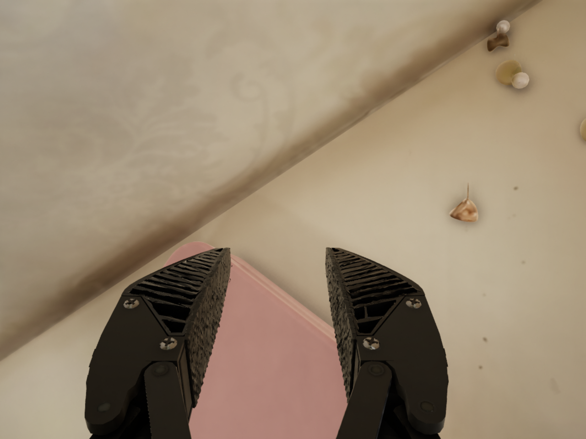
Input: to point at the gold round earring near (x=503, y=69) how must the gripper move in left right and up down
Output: 5.4 in right; 2.3 in up
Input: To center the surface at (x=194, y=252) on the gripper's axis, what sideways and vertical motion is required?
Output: 2.2 in left; 1.7 in down
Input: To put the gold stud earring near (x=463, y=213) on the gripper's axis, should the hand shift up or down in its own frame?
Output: down
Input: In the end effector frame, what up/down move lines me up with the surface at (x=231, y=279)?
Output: 1.9 in down
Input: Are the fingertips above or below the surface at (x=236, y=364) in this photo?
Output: above
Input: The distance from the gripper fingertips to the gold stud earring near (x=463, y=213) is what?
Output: 5.0 in
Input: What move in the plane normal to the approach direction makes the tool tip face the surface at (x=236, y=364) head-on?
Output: 0.9 in left; 3.1 in down
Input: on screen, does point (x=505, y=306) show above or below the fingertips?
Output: below
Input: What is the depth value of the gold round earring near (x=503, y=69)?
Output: 11.6 in
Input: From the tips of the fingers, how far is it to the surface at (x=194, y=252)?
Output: 4.2 in
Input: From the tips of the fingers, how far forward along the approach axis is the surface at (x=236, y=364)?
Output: 0.8 in
